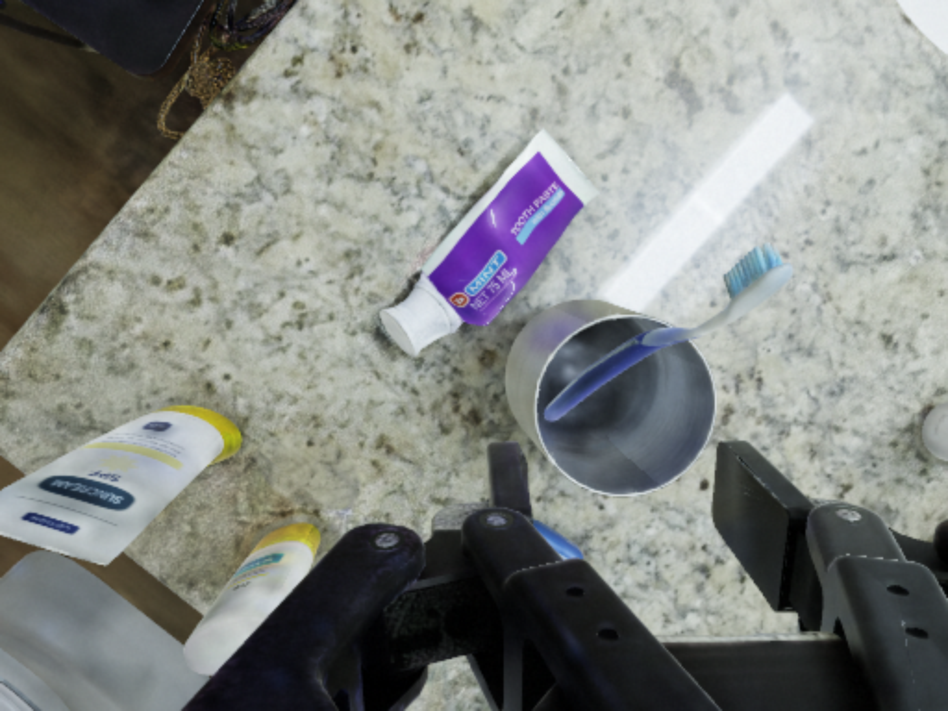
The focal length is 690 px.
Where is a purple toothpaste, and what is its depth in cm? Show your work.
Location: (476, 291)
Opposite edges: (443, 308), (573, 161)
Size in pixels = sqrt((573 - 443)^2 + (308 - 161)^2) = 196 px
Actual size ≈ 10.7 cm
Distance = focal length * actual size / size in pixels = 690 * 10.7 / 196 = 37.7 cm
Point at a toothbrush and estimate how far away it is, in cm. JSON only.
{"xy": [765, 263], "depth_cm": 22.9}
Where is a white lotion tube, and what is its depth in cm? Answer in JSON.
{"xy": [115, 498], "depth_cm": 27.5}
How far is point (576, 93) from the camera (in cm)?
38.6
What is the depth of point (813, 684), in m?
0.082
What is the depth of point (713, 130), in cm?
39.1
